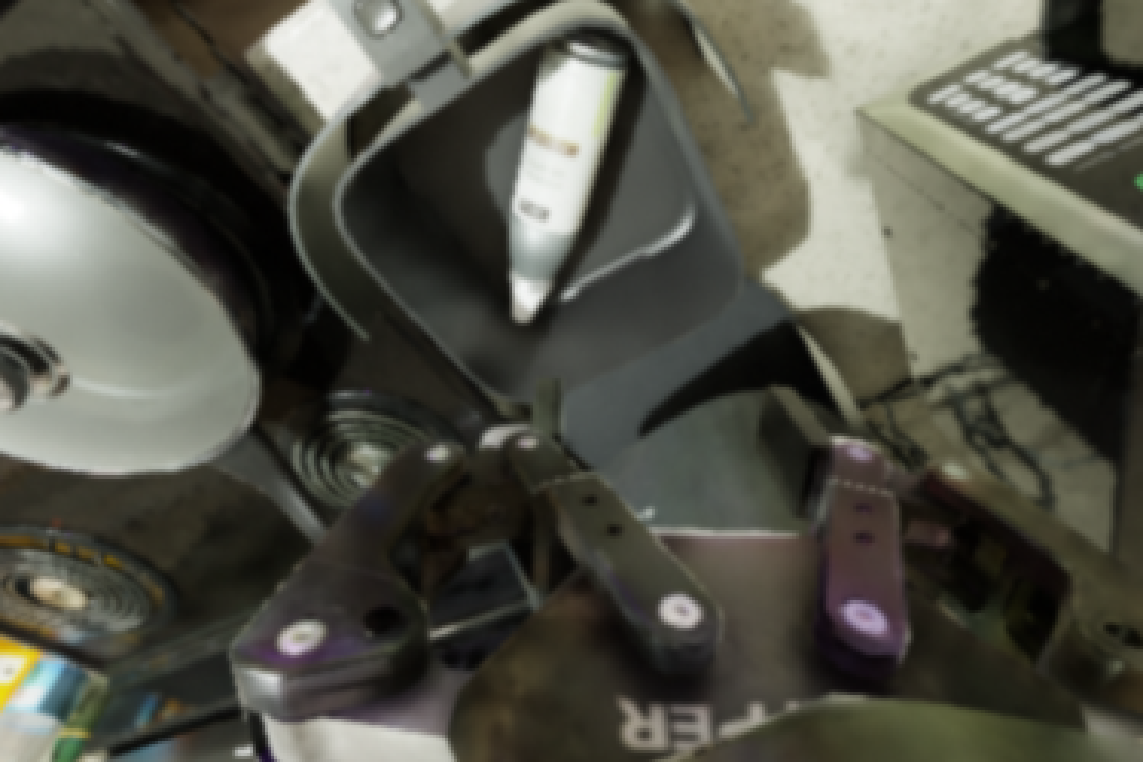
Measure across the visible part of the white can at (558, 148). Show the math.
Actual span ≈ 20.6 cm
Opposite edges: (512, 312), (592, 34)
Span in the image = √((592 − 512)² + (312 − 34)²) = 289 px
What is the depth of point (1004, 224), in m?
0.278
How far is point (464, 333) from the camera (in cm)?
42.0
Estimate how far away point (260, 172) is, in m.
0.373
